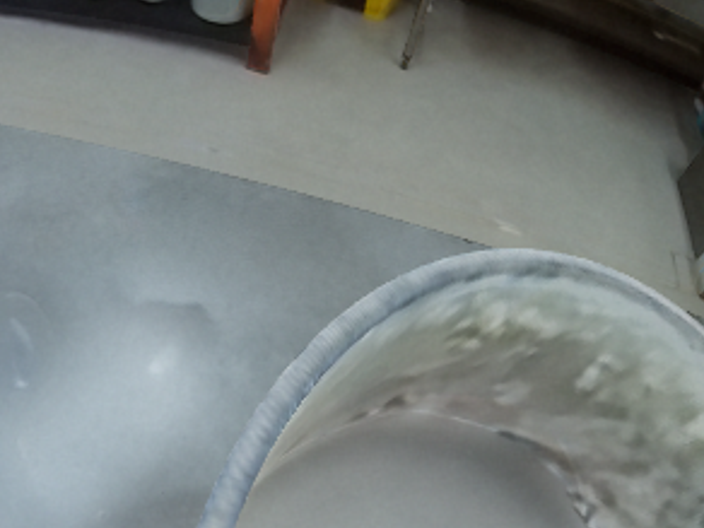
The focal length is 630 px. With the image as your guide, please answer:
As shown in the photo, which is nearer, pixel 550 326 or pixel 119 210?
pixel 550 326

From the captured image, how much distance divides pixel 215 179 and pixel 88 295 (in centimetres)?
17.1

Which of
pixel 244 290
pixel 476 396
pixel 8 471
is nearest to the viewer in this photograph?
pixel 476 396

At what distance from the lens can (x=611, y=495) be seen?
25.8 cm

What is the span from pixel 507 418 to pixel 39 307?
1.235 feet

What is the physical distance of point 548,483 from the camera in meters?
0.28

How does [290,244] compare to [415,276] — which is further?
[290,244]

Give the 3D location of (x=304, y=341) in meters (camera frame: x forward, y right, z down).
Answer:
(0.505, -0.037, 0.062)

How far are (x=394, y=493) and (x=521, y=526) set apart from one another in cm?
7.0

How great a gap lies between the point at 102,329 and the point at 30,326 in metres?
0.06

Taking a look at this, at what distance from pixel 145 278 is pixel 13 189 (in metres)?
0.17

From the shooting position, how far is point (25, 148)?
0.56 m

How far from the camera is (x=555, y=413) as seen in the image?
25.2 centimetres

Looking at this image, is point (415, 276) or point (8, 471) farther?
point (8, 471)

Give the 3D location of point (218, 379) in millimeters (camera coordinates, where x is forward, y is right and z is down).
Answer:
(466, -100, 88)

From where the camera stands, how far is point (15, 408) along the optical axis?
409 millimetres

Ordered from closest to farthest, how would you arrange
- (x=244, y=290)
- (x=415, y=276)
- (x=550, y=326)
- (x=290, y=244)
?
(x=415, y=276), (x=550, y=326), (x=244, y=290), (x=290, y=244)

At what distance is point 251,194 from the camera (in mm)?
583

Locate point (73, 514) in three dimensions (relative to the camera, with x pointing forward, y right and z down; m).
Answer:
(0.378, -0.184, 0.173)

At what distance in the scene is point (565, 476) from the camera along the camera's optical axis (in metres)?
0.27

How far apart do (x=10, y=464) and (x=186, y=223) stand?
0.26 meters

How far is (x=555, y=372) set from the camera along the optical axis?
0.23 meters

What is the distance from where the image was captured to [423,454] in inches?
10.88
